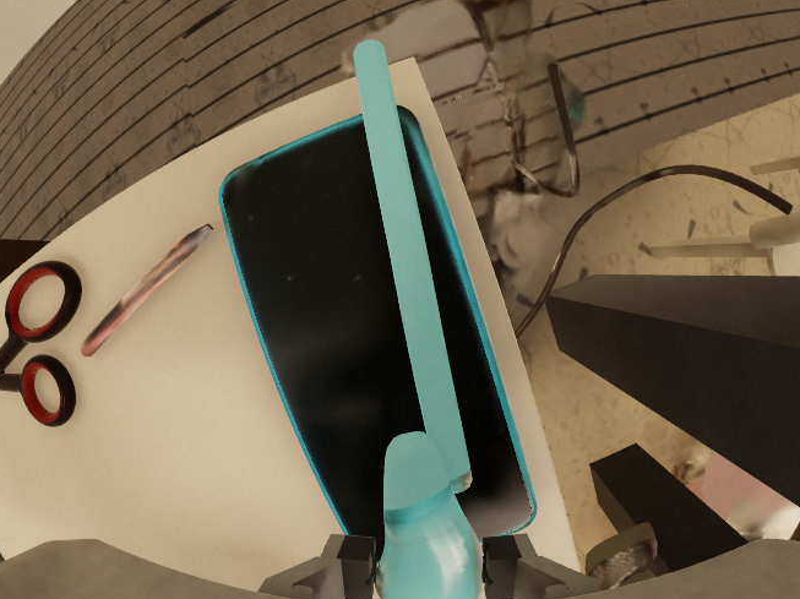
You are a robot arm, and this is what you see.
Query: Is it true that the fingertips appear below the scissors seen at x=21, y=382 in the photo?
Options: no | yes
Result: yes
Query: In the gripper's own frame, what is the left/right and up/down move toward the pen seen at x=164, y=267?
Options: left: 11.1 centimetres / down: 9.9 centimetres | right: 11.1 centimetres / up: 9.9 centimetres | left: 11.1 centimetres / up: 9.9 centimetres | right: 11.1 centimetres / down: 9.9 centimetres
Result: left: 11.1 centimetres / up: 9.9 centimetres
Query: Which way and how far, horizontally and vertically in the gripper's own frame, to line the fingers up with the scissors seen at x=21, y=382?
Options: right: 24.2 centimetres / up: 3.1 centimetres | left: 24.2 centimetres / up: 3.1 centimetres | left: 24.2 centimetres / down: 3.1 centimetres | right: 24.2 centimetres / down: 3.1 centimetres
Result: left: 24.2 centimetres / up: 3.1 centimetres
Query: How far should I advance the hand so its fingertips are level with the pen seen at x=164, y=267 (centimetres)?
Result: 2.1 centimetres
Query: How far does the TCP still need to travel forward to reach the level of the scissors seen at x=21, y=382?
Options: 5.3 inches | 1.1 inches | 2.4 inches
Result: 1.1 inches
